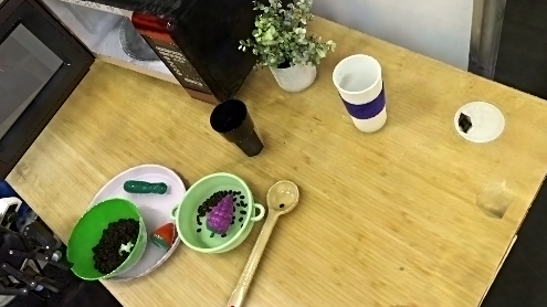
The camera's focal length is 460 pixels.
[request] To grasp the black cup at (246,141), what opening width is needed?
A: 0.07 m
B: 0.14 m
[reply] A: 0.07 m
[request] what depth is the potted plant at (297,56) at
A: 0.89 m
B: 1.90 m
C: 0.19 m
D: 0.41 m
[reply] A: 0.89 m
